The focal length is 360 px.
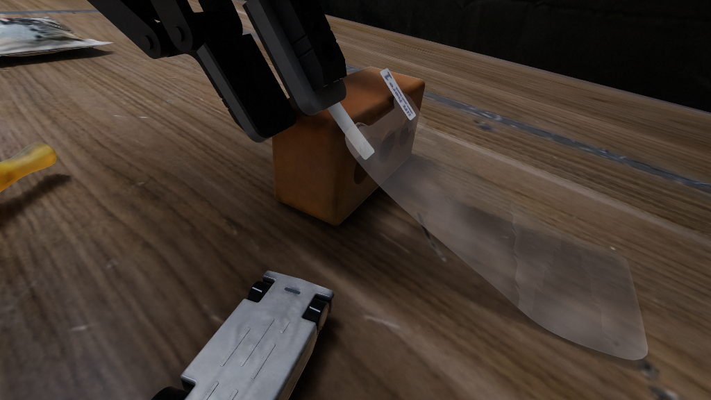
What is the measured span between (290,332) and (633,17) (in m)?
0.584

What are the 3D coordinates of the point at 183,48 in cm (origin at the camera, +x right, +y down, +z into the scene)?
(-6.1, -5.3, 12.5)

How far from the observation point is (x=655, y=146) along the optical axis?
31.9 cm

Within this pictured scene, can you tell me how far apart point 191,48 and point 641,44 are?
566 millimetres

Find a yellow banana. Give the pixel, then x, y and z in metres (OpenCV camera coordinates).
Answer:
(16, 168), at (-0.162, -0.015, 0.169)

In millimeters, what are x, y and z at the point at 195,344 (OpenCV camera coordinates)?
(-55, 50, 122)

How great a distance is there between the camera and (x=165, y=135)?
245mm

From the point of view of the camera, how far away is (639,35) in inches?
18.12

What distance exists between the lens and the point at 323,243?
171mm

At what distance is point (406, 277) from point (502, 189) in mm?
109

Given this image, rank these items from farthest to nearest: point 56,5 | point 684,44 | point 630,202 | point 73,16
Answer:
point 56,5, point 73,16, point 684,44, point 630,202

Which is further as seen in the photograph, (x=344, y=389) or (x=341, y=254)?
(x=341, y=254)

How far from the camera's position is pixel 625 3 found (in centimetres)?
45.8

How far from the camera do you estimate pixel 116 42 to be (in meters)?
0.424

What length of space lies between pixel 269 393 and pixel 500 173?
20.8cm

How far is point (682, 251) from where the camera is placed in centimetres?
19.4

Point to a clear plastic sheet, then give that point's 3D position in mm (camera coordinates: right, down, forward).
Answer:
(344, 122), at (-4, -32, 145)

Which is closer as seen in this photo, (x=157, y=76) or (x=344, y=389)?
(x=344, y=389)

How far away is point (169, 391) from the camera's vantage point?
0.092 m
